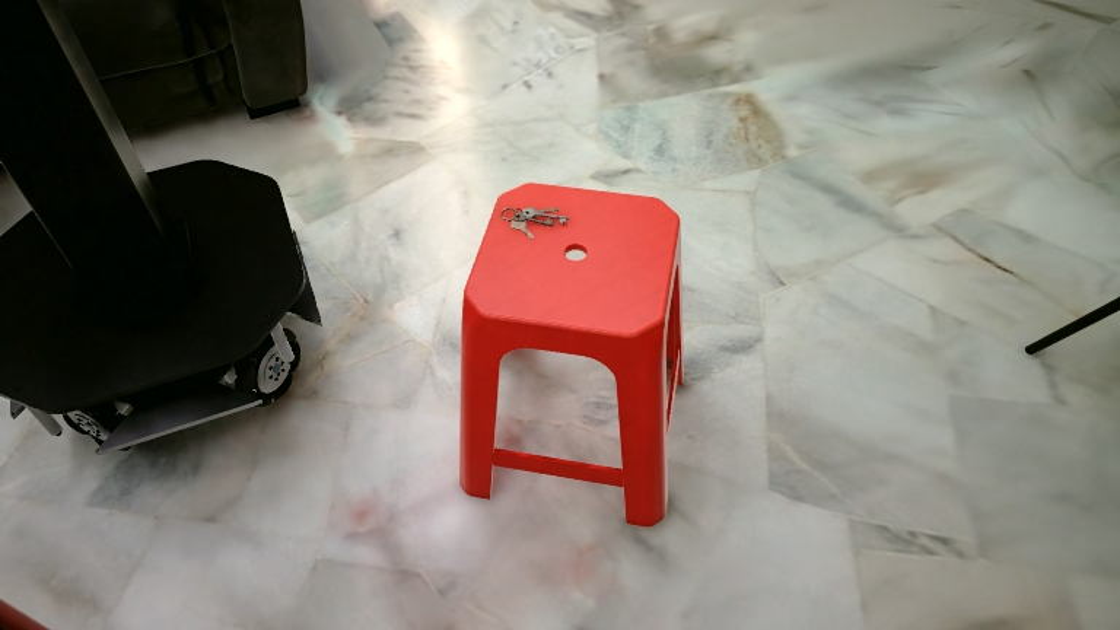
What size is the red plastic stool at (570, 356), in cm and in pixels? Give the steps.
True size ≈ 45.5 cm
Opposite edges: (556, 476), (591, 189)
Apparent size = sqrt((591 - 556)^2 + (476 - 189)^2) = 289 px
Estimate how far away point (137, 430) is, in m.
1.356
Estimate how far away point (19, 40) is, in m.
1.034
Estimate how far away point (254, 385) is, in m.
1.448
